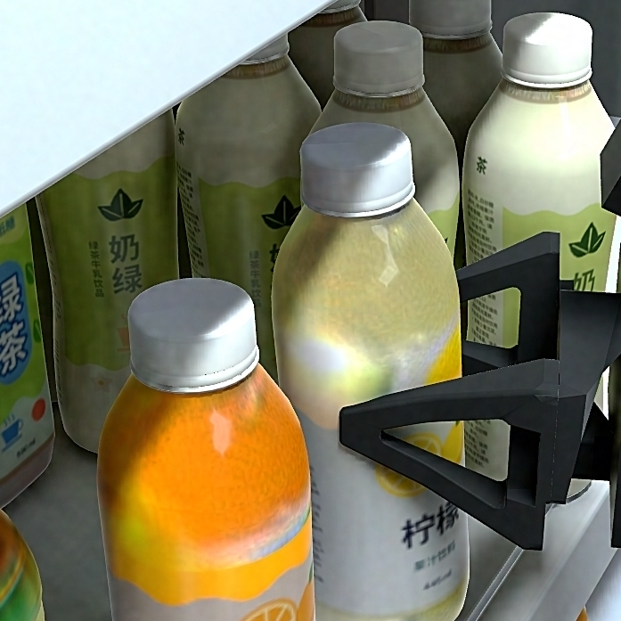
d(the surface at (110, 142), the orange juice bottle at (191, 517)): 7.5 in
camera range to the orange juice bottle at (191, 517): 19.1 in
the surface at (162, 552) range from camera: 19.4 in
sensor-to-surface at (320, 609) distance: 24.4 in
